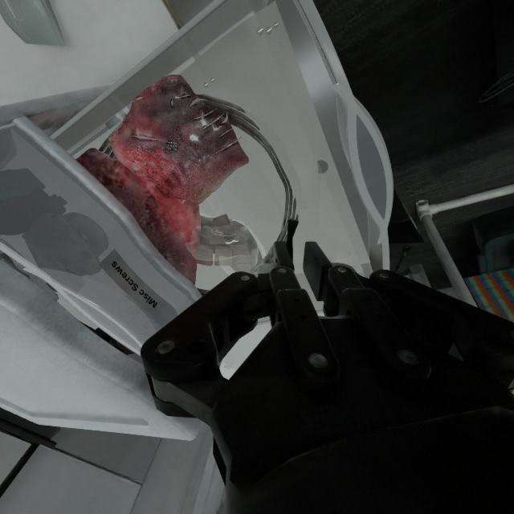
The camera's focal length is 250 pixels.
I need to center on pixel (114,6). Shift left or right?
left

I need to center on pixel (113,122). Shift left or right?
left

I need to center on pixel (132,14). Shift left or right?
left

